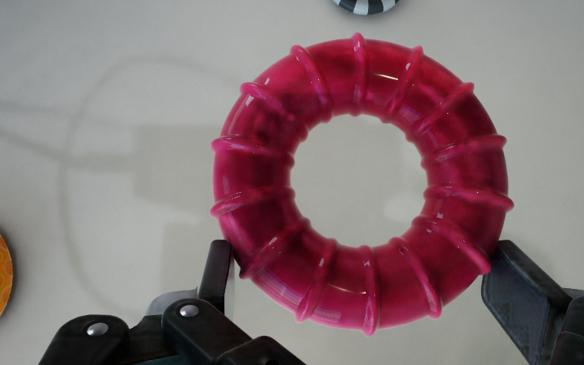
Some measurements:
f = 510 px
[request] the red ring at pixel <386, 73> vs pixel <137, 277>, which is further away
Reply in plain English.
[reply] That would be pixel <137, 277>.
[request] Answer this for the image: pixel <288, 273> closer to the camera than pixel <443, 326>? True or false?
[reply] True.
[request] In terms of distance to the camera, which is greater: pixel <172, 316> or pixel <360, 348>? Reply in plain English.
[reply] Pixel <360, 348>.
